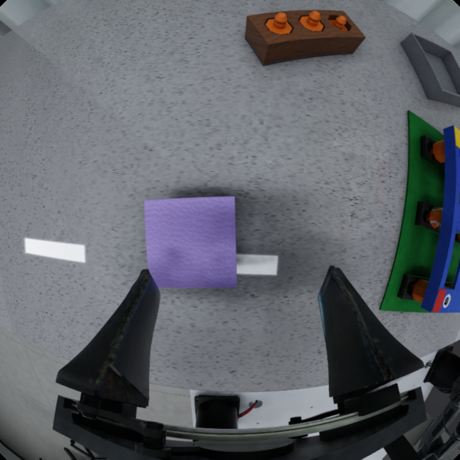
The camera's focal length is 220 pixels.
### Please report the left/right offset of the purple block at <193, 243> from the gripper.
left 28 mm

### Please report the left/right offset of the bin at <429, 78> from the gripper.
right 275 mm

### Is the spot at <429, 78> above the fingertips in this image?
yes

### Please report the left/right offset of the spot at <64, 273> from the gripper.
left 193 mm

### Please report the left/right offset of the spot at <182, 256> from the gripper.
left 36 mm

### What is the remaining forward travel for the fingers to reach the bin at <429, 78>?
201 mm

